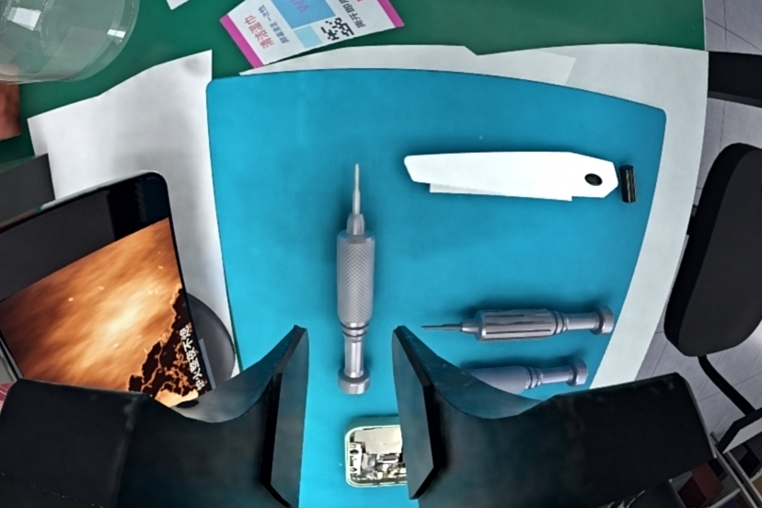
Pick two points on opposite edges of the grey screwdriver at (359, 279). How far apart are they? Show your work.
Real size ≈ 1.6 cm
Endpoints: (336, 279), (373, 279)
Apparent size = 373 - 336 = 37 px
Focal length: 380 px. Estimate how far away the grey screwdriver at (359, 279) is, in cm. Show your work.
Depth = focal length · real size / apparent size = 380 · 1.6 / 37 = 16.4 cm
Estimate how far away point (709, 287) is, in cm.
51.8
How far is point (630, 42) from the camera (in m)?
0.129
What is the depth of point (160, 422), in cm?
3.4
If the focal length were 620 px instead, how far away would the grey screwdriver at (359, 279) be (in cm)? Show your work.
Depth = focal length · real size / apparent size = 620 · 1.6 / 37 = 26.8 cm
